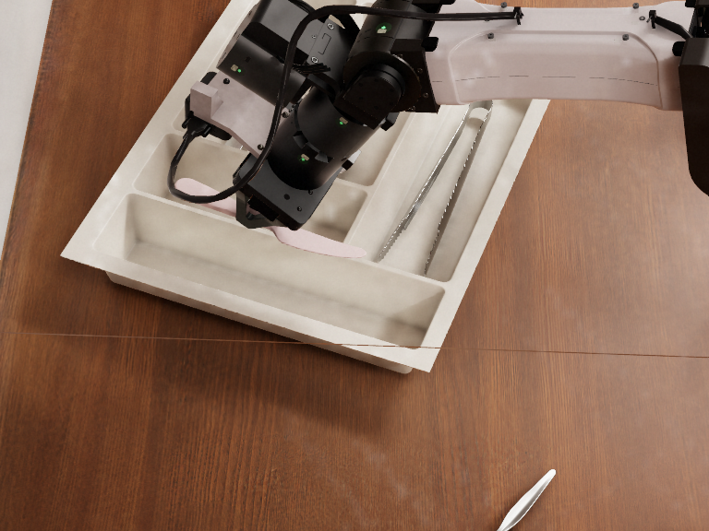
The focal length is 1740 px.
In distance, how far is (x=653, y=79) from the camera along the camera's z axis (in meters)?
1.155

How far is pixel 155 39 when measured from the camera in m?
1.737

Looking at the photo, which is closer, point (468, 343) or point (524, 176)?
point (468, 343)

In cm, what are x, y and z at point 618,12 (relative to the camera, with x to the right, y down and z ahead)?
(17.9, -17.2, 117.8)

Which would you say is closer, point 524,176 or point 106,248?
point 106,248

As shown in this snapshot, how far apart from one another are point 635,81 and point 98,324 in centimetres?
54.8

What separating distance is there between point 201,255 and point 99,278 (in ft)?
0.302

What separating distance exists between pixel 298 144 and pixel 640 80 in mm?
279

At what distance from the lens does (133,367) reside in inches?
57.36

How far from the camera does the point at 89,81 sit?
1691 mm

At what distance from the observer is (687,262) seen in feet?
5.125

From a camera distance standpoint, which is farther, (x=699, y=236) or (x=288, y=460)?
(x=699, y=236)

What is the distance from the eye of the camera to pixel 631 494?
1.391m

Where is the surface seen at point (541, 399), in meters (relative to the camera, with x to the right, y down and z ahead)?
(0.156, 0.112, 1.451)

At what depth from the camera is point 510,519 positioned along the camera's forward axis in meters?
1.357

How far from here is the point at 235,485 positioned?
4.532 ft

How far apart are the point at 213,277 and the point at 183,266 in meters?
0.030

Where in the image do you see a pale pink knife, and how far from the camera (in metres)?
(326, 248), 1.418 metres
